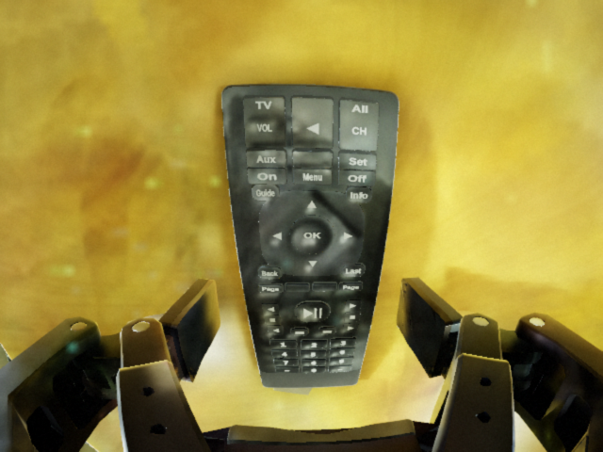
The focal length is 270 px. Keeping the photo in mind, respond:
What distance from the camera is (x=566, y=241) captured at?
0.255 ft

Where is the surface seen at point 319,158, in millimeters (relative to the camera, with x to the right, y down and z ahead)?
(6, -21, 85)

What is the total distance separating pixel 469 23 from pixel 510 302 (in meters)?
0.128

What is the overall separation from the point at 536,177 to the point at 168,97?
0.463ft

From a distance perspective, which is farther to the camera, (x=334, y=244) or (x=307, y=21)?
(x=334, y=244)

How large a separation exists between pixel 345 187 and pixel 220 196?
2.39 inches

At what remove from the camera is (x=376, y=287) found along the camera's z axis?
0.109 m

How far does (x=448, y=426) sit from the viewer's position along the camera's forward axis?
0.026 m

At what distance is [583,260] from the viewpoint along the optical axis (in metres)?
0.071

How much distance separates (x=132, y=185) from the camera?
0.096m

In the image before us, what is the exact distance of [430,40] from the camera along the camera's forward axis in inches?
2.49

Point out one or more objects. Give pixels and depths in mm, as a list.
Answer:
- black remote control (303, 298): 110 mm

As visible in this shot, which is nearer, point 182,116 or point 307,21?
point 307,21

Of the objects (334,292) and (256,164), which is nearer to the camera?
(256,164)

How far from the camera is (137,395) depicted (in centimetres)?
3.2

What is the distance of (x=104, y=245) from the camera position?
0.100 m

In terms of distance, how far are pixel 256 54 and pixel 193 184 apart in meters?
0.062

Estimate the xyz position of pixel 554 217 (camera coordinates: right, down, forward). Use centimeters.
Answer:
(10.7, -0.3, 8.0)
